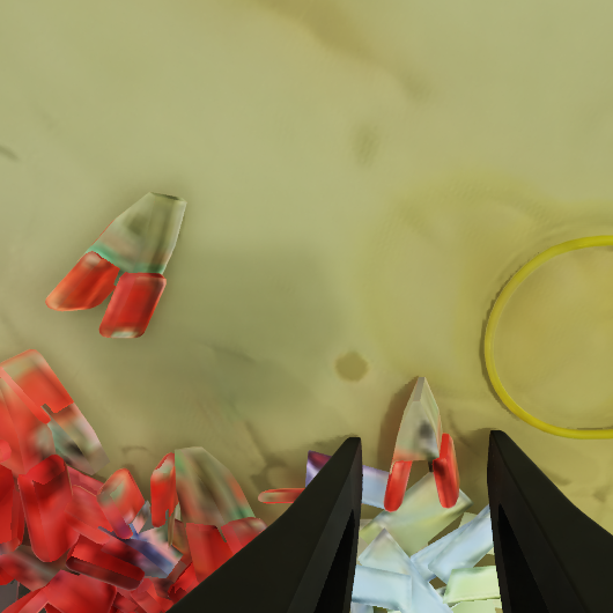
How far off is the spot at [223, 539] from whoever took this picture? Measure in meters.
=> 0.127
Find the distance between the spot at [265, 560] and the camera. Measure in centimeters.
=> 6.9
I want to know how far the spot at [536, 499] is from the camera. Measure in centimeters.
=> 7.0
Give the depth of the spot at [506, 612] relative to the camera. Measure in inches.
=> 3.4
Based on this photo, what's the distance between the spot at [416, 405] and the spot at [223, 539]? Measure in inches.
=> 2.5
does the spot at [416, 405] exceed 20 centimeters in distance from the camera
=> no
